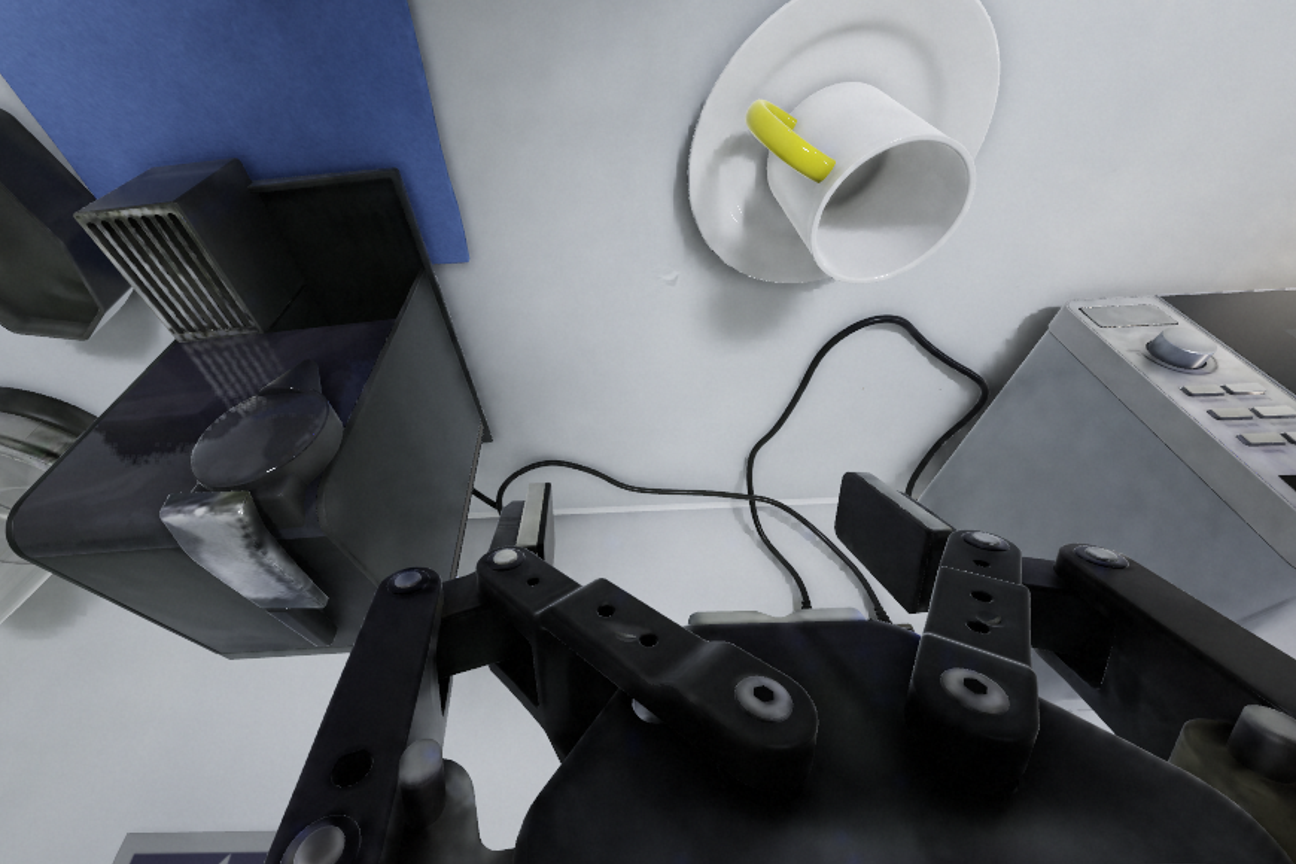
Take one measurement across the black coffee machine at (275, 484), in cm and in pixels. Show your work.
True size ≈ 30.5 cm
Edge pixels: (168, 630), (433, 271)
Size in the image = √((433 − 168)² + (630 − 271)²) = 446 px
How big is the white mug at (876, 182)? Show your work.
True size ≈ 12.0 cm
Edge pixels: (819, 91), (925, 259)
Size in the image = √((925 − 819)² + (259 − 91)²) = 199 px
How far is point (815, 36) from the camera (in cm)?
28.9
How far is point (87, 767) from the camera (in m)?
0.506
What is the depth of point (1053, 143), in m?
0.343
